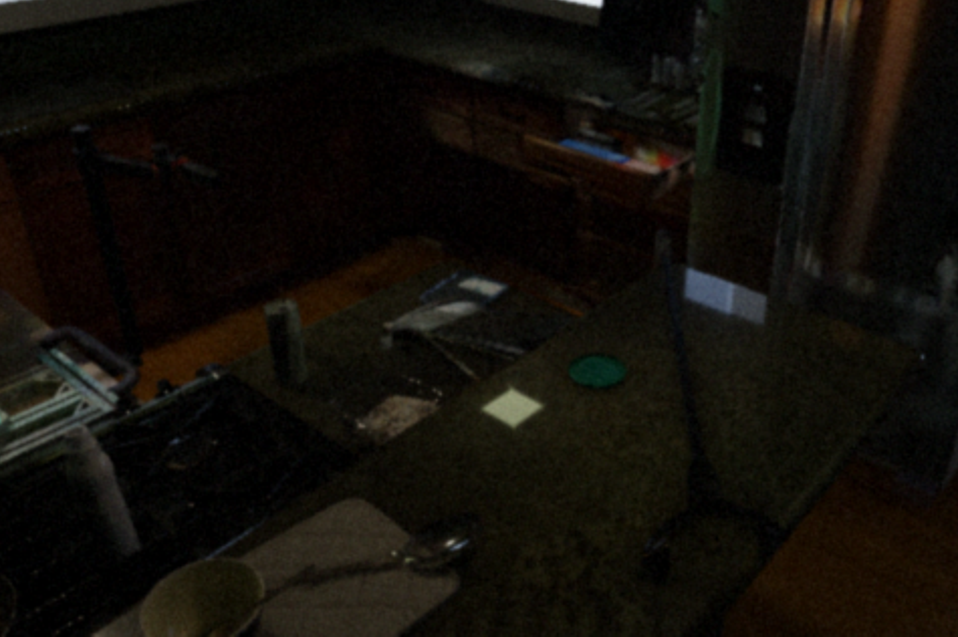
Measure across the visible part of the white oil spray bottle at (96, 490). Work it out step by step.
Physical size ≈ 18.7 cm
Opposite edges: (73, 427), (122, 559)
Size in pixels = √((122 − 73)² + (559 − 427)²) = 141 px
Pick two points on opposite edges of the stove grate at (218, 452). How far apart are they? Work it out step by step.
Physical size ≈ 22.2 cm
Opposite edges: (135, 506), (268, 420)
Size in pixels = √((268 − 135)² + (506 − 420)²) = 158 px
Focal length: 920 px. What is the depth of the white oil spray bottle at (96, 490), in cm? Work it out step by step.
Distance = focal length × physical size / size in pixels = 920 × 18.7 / 141 = 122.0 cm
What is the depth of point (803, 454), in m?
1.214
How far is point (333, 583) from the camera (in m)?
0.995
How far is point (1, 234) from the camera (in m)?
2.773
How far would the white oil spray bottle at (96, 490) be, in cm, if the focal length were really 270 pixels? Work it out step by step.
Distance = focal length × physical size / size in pixels = 270 × 18.7 / 141 = 35.8 cm
